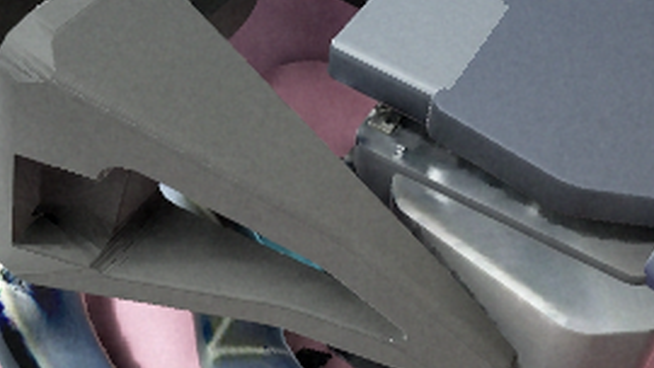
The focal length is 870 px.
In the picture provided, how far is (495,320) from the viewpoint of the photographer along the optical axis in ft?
0.409

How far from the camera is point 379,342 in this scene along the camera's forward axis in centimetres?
13.3

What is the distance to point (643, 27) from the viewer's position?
0.126 meters

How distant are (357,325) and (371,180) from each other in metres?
0.022

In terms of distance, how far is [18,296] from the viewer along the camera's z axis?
216 millimetres

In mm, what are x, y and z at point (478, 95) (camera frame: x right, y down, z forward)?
(21, -12, 116)

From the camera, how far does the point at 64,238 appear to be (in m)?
0.139

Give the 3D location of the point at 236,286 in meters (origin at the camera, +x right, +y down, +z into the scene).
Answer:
(-0.013, 0.015, 0.138)

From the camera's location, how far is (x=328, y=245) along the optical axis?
0.115 meters

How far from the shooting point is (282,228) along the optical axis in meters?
0.113

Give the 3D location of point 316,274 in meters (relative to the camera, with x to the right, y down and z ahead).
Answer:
(-0.001, 0.014, 0.139)

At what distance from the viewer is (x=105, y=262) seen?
0.141 m

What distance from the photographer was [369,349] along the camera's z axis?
0.137m
